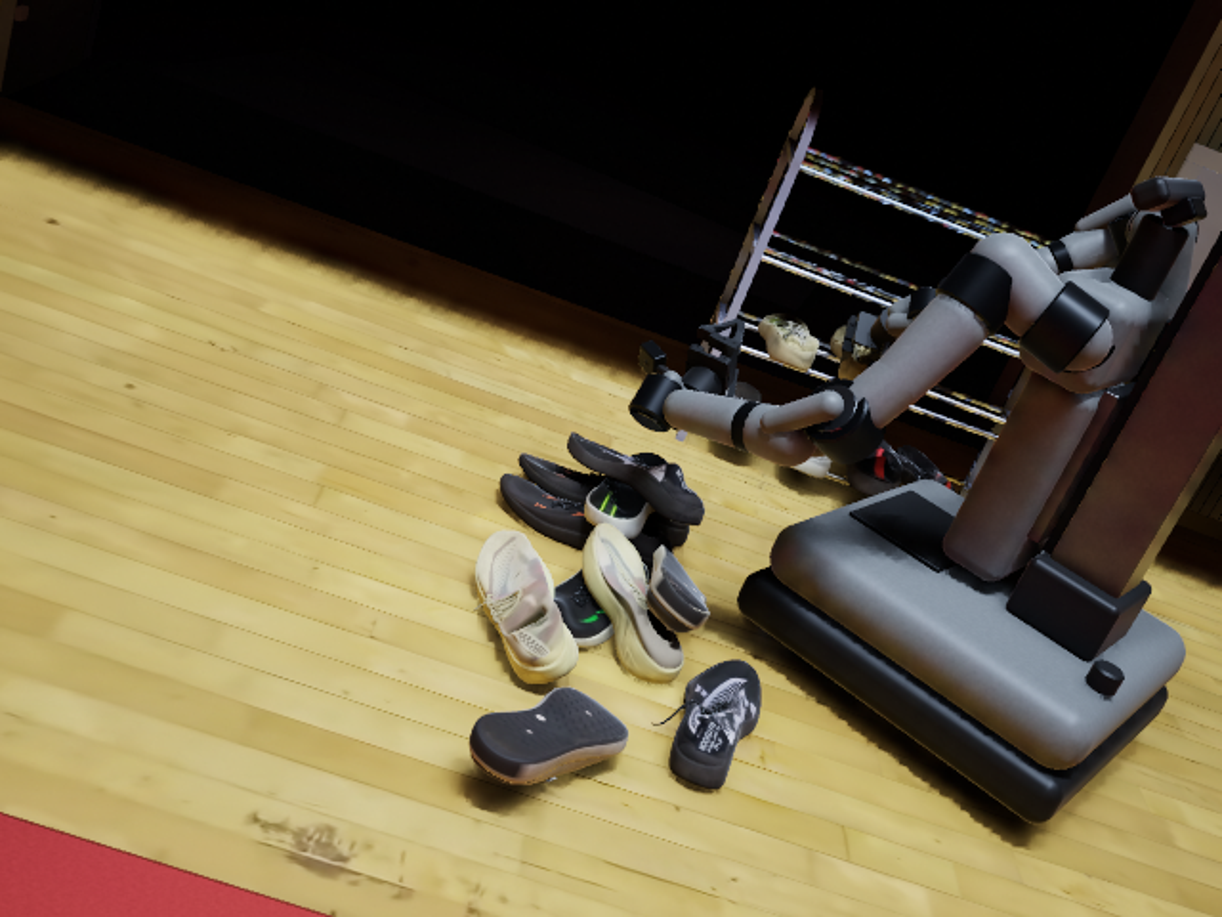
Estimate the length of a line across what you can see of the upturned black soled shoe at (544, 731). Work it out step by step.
Physical size ≈ 7.9 cm
Opposite edges: (535, 705), (561, 775)
Size in the image = √((561 - 535)² + (775 - 705)²) = 75 px
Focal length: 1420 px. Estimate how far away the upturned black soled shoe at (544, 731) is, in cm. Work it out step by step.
Depth = focal length × physical size / size in the image = 1420 × 7.9 / 75 = 149.6 cm
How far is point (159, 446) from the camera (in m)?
1.848
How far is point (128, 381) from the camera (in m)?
1.972
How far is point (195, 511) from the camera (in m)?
1.743
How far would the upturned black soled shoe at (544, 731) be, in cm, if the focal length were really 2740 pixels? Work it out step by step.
Depth = focal length × physical size / size in the image = 2740 × 7.9 / 75 = 288.6 cm
